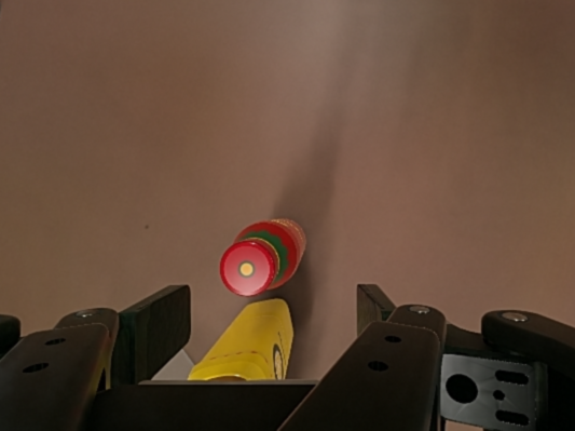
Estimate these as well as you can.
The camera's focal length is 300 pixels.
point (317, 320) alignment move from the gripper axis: 3 centimetres to the right, then 10 centimetres down
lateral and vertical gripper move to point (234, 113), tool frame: 8 centimetres to the left, then 16 centimetres up
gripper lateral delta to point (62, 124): 31 centimetres to the left
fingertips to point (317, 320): 28 centimetres
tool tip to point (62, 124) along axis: 27 centimetres
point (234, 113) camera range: 38 centimetres
